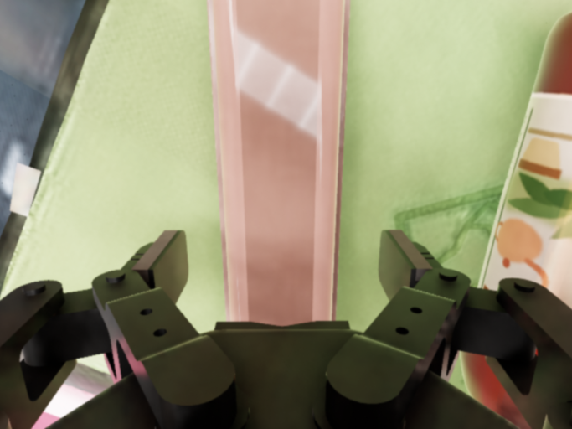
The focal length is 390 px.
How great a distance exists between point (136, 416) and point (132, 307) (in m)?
0.026

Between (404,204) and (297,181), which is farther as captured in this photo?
(404,204)

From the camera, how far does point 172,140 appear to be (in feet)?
0.529

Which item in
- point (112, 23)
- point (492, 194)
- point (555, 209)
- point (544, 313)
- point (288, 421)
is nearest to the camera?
point (288, 421)

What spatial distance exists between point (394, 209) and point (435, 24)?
0.247 ft

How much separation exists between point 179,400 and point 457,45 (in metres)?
0.155

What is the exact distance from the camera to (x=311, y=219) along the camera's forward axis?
145mm

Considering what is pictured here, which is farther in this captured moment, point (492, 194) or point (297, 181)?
point (492, 194)

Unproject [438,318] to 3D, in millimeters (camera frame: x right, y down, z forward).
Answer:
(32, 22, 80)

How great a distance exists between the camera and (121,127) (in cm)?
15.9

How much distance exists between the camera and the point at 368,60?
0.151 m

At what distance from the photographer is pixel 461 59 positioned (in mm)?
151

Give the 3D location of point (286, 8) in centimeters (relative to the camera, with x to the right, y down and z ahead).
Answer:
(0.0, -6.5, 12.2)

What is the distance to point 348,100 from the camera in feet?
0.512

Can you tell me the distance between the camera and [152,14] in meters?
0.146

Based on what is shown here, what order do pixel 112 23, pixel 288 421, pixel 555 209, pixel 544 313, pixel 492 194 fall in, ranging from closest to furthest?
pixel 288 421, pixel 544 313, pixel 555 209, pixel 112 23, pixel 492 194

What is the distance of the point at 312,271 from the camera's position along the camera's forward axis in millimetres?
152

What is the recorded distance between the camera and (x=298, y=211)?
14.4 cm

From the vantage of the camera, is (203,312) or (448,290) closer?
(448,290)

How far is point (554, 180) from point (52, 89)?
186mm

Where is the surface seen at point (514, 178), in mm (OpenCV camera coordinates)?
(82, -13, 138)

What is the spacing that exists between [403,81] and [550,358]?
0.111 meters

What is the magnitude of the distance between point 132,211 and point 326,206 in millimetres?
86
